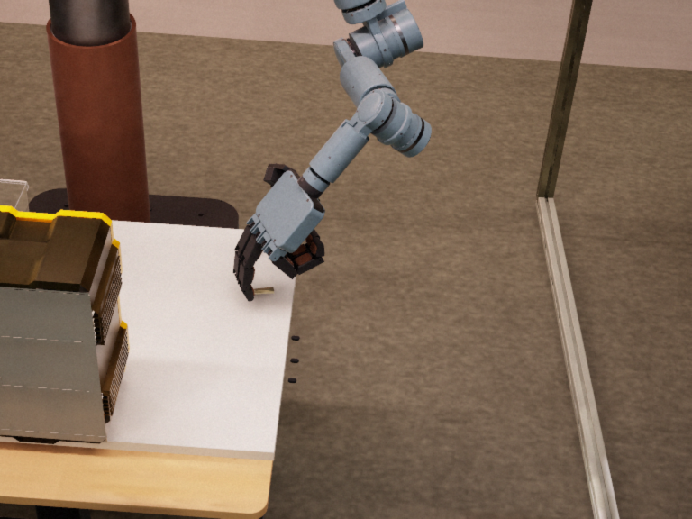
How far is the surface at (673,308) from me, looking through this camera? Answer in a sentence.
The depth is 2.99 m.
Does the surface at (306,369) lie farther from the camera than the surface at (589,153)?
no
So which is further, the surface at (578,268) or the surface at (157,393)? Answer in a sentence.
It's the surface at (578,268).
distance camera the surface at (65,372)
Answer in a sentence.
I'd say 1.69 m.
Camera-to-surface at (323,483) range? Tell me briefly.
Close to 2.54 m.
